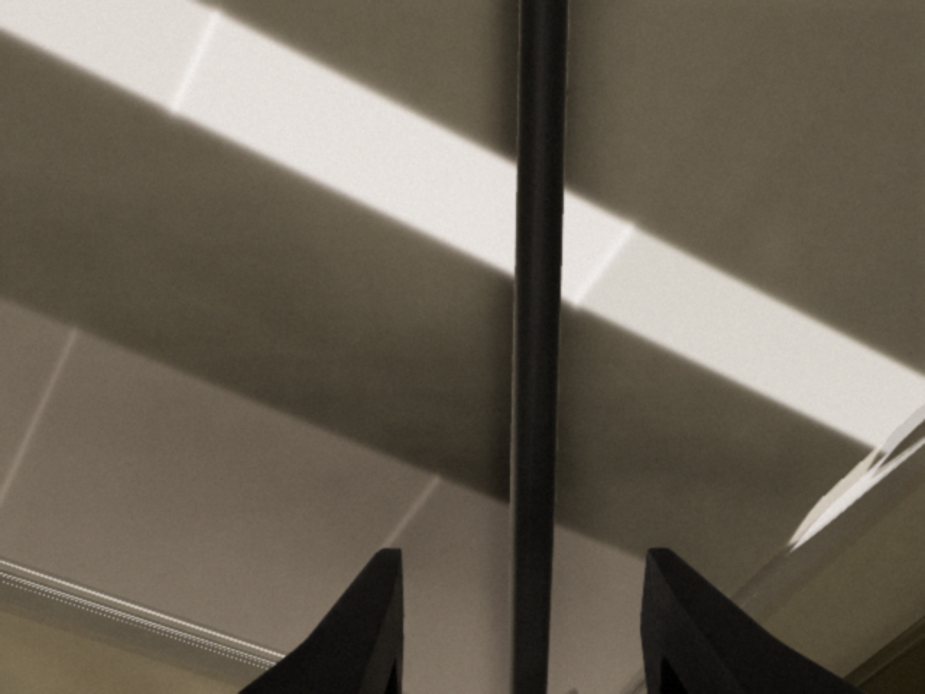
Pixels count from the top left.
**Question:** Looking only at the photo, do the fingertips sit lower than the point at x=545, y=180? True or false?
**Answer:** True.

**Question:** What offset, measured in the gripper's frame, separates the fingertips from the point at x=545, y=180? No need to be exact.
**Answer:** Along the gripper's own axes, the point at x=545, y=180 is offset from the fingertips by 0 inches right, 2 inches up and 0 inches forward.

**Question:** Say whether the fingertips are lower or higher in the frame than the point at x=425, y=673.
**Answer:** In the frame, the fingertips appear higher than the point at x=425, y=673.

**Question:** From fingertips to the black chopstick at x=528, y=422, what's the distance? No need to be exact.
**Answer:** The Euclidean distance from the gripper fingertips to the black chopstick at x=528, y=422 is 1 inch.

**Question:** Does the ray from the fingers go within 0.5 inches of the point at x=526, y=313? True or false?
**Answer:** false

